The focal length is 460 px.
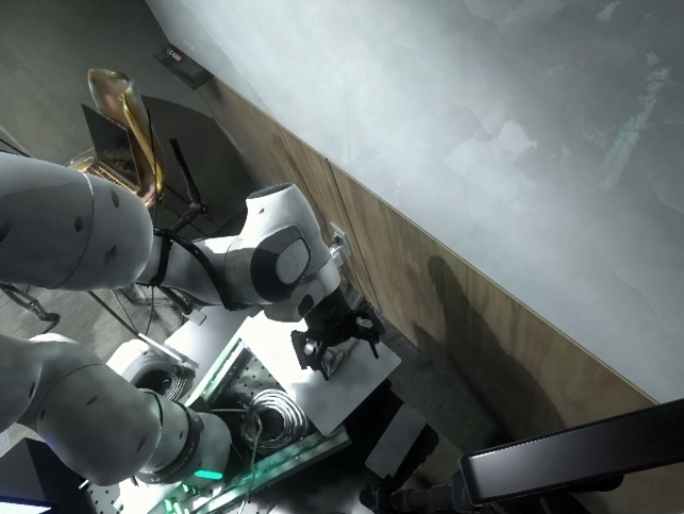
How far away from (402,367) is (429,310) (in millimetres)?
490

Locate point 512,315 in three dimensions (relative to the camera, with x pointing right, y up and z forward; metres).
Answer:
(0.316, -0.108, 0.871)

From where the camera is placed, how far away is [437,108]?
1.996ft

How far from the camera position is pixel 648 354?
61.8 centimetres

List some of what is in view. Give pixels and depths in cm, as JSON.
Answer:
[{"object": "rounded hollow casing", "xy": [135, 367], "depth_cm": 96.0}, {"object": "grey rectangular slab", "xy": [401, 428], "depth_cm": 84.4}, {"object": "grey cable coil", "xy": [249, 416], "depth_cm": 91.1}]

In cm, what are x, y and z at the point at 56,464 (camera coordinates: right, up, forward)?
(-56.8, -41.2, 90.2)

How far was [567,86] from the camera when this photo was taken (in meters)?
0.43

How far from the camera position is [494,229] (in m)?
0.71

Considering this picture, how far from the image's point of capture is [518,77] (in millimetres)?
466

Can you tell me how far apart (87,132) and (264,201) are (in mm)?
1335

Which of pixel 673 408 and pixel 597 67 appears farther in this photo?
pixel 597 67

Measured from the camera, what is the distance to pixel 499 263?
0.77m

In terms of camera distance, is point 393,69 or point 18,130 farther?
point 18,130

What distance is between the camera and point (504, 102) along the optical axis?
506mm

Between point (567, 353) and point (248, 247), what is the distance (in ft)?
1.89

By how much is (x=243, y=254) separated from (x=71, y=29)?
1310 mm

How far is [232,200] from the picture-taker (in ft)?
7.30

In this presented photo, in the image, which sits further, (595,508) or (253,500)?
(595,508)
